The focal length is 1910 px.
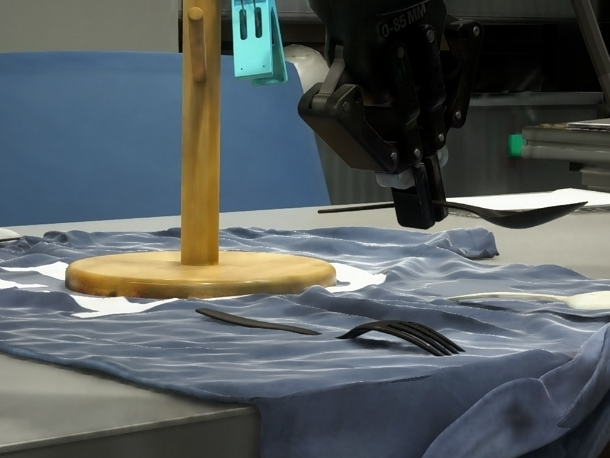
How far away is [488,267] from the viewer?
49.81 inches

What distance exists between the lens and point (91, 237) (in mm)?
1412

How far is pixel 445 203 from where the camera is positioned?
3.315 ft

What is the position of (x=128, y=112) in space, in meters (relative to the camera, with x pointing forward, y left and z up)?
(2.033, 0.188, 0.124)

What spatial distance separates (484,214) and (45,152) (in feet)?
3.440

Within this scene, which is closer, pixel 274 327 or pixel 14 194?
pixel 274 327

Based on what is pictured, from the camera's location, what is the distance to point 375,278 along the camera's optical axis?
117.0 cm

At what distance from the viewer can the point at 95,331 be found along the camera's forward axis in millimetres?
965

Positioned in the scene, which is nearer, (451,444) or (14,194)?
(451,444)

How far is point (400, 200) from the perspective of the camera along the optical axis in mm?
1021

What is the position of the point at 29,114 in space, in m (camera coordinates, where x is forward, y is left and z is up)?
(1.976, 0.285, 0.118)

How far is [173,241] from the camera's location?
1409 mm

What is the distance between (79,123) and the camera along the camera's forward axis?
2004mm

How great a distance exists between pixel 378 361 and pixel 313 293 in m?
0.213

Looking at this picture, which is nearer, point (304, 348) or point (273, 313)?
point (304, 348)

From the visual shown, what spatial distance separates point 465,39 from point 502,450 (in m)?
0.270

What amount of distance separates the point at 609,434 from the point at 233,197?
118.8 cm

